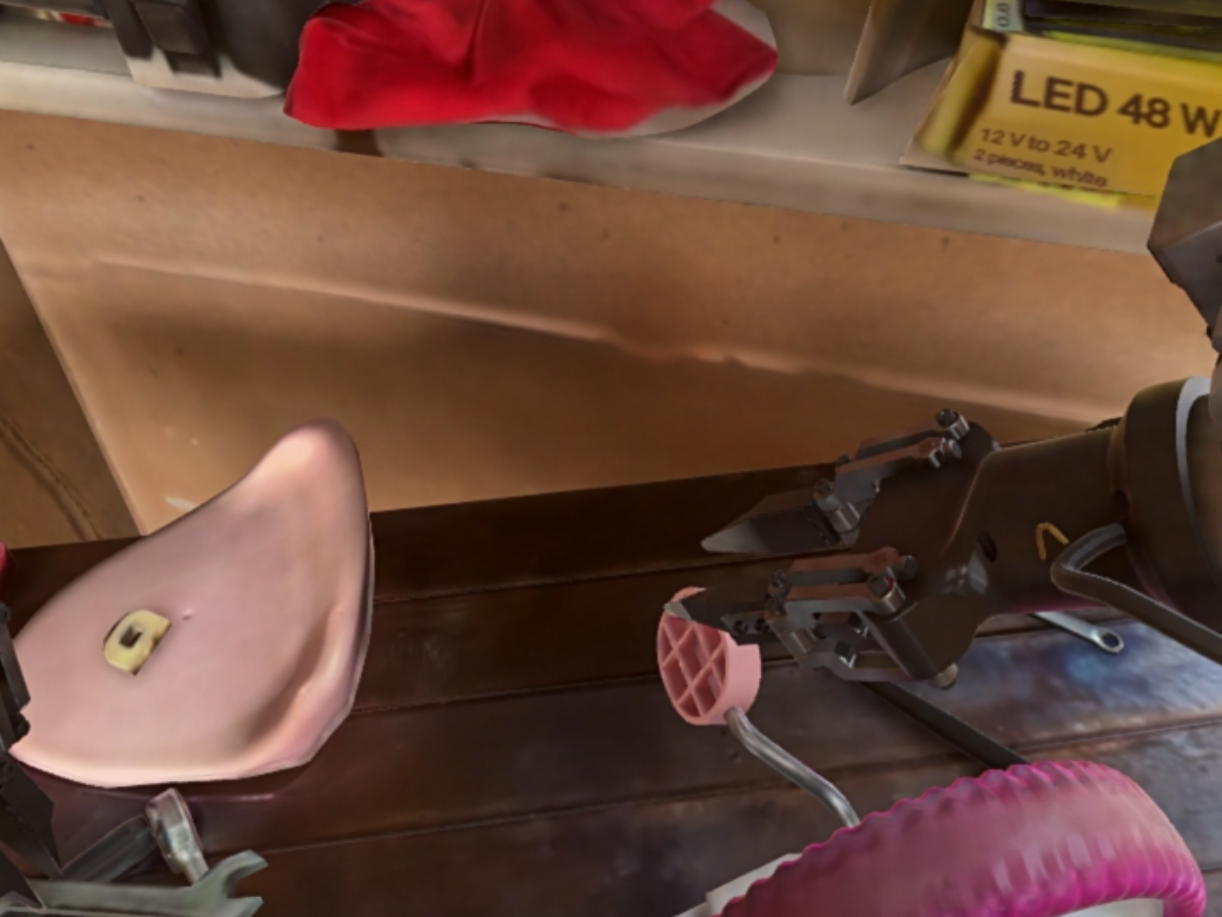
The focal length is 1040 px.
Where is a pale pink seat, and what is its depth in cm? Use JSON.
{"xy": [233, 699], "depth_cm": 58.5}
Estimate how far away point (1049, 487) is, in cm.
28.7
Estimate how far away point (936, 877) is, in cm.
33.3
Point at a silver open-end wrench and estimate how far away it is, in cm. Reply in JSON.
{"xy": [205, 905], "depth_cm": 37.2}
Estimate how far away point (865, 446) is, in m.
0.37
